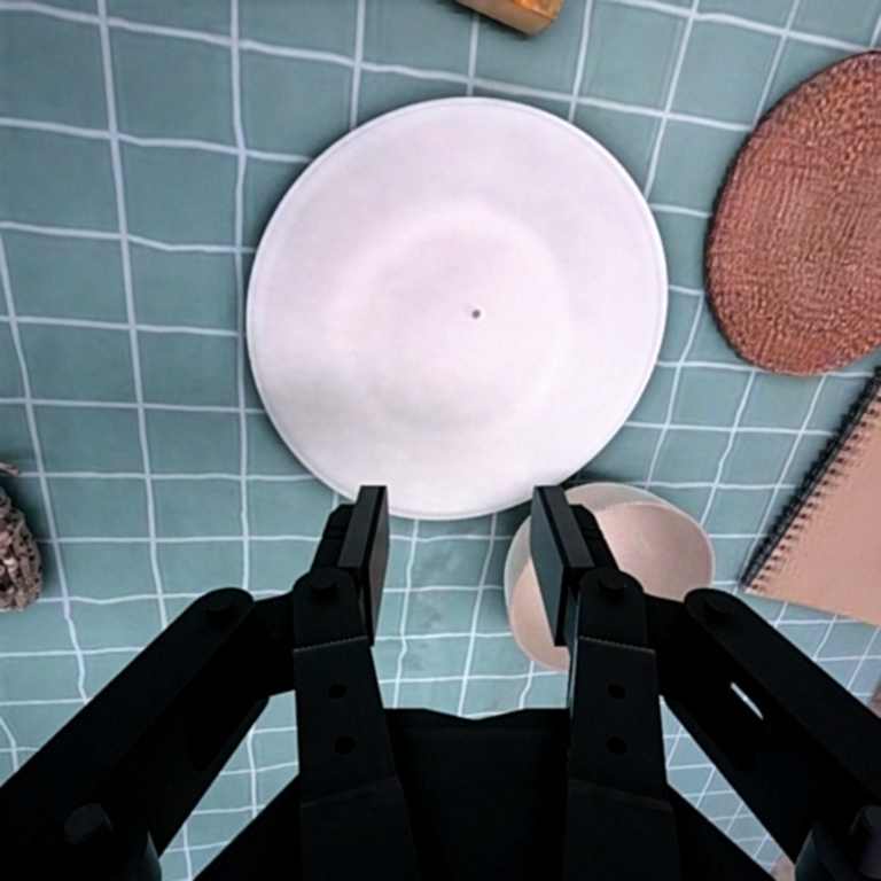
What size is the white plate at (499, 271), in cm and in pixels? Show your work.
Real size ~ 20.4 cm
Opposite edges: (300, 462), (608, 153)
Size in pixels = sqrt((608 - 300)**2 + (462 - 153)**2) = 436 px
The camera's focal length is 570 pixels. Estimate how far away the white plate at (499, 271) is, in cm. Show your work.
Distance from the camera = focal length * real size / size in pixels = 570 * 20.4 / 436 = 26.7 cm
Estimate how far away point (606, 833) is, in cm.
6.3
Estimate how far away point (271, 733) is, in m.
0.388
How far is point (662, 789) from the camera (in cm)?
7.0
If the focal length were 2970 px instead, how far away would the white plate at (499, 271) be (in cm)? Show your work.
Distance from the camera = focal length * real size / size in pixels = 2970 * 20.4 / 436 = 139.0 cm
